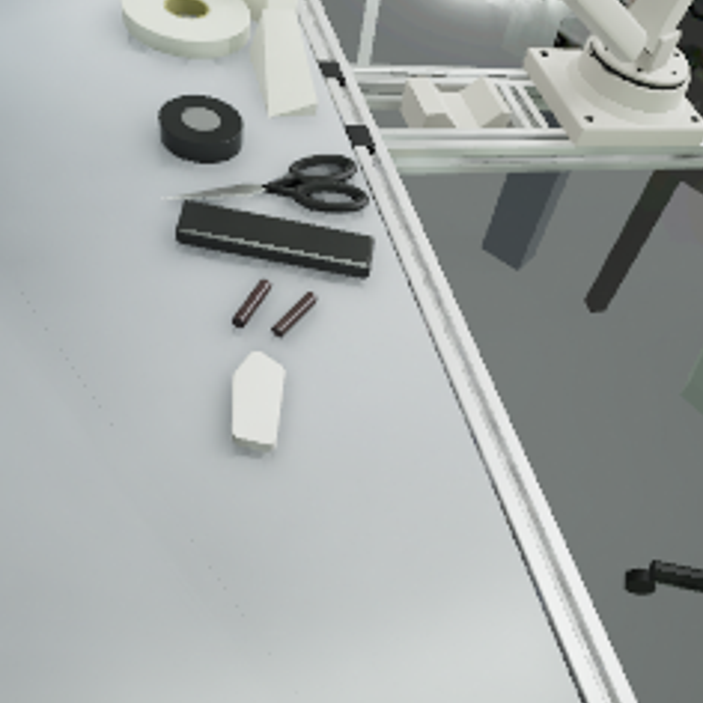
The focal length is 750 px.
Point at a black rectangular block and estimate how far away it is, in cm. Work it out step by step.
Position in the image: (201, 221)
Opposite edges: (178, 220), (371, 259)
Size in pixels = √((371 - 178)² + (259 - 220)²) = 197 px
Physical size ≈ 14.1 cm
Depth = focal length × physical size / size in pixels = 750 × 14.1 / 197 = 53.7 cm
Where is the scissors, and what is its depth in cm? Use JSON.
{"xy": [335, 183], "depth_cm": 61.3}
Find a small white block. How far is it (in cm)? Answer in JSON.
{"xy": [254, 427], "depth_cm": 46.4}
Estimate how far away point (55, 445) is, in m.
0.439
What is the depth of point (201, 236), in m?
0.542
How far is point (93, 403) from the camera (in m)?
0.461
